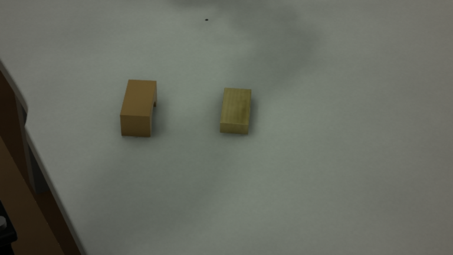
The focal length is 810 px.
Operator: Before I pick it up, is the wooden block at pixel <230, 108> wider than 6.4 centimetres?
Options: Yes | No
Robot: No
